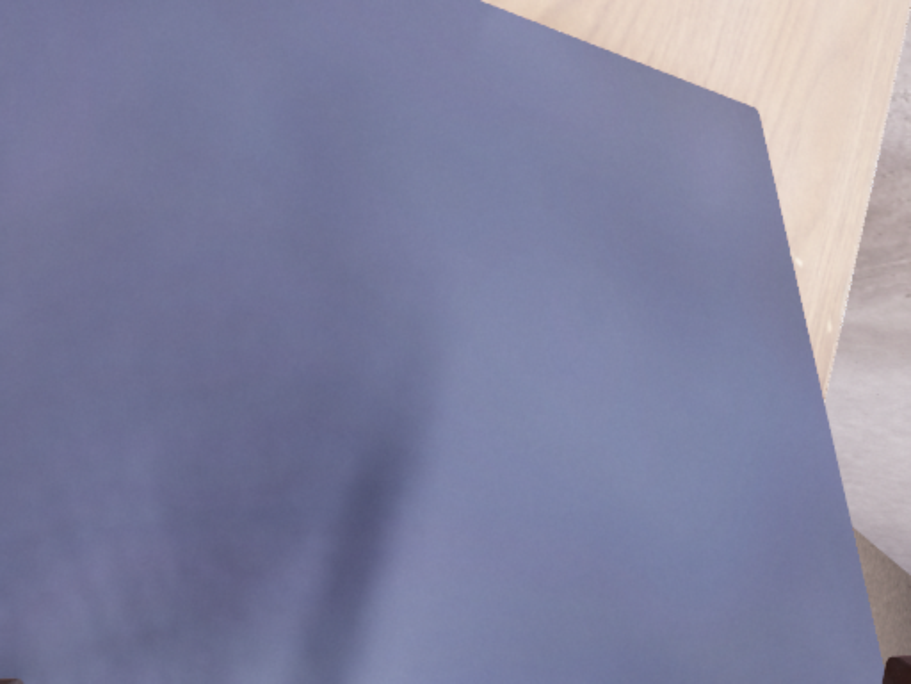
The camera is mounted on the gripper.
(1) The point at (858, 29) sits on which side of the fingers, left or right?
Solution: right
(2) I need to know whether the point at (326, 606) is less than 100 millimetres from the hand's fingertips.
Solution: Yes.
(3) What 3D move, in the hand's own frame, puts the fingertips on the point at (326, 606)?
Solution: Left: 24 millimetres, down: 30 millimetres, forward: 57 millimetres.
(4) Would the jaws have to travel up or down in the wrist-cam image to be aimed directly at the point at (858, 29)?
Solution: up
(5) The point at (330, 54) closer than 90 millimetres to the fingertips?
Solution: No.
